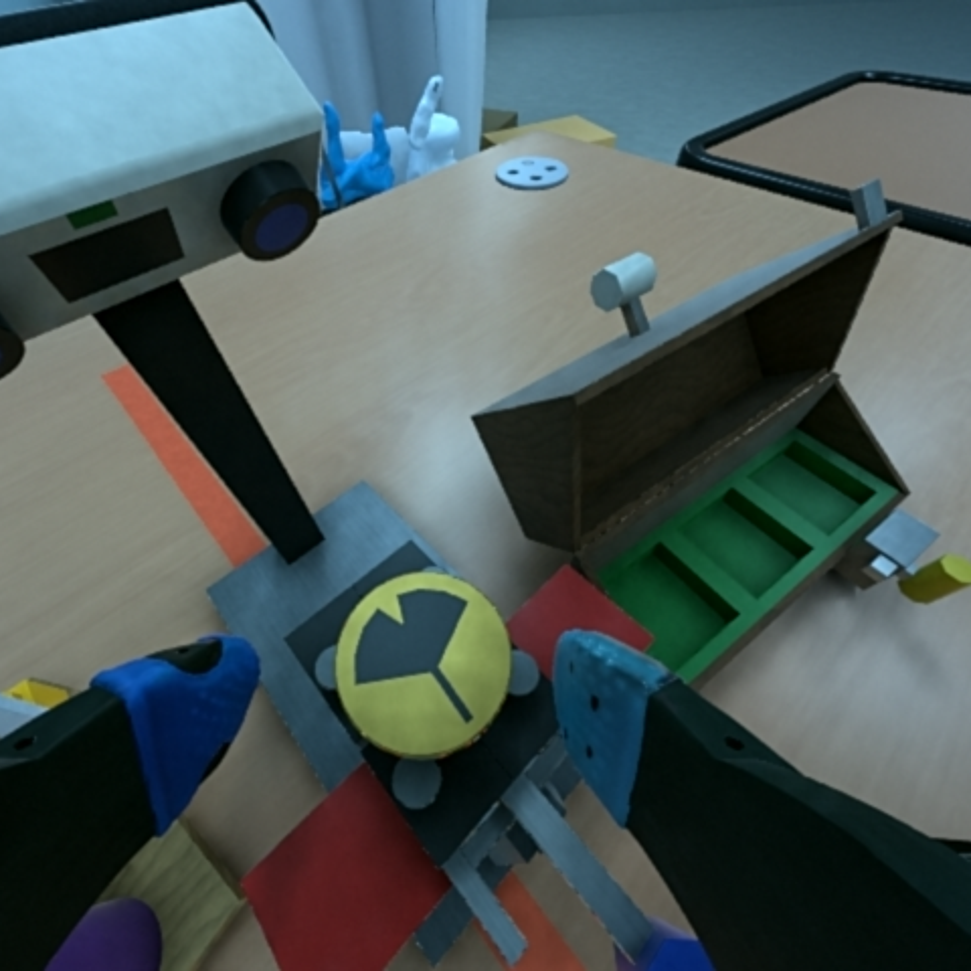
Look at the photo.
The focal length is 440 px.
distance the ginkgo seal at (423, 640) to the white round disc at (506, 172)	57.2 centimeters.
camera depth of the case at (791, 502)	23.1 centimeters.
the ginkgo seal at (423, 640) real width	3.9 centimeters.
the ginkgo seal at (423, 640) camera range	10.0 centimeters.
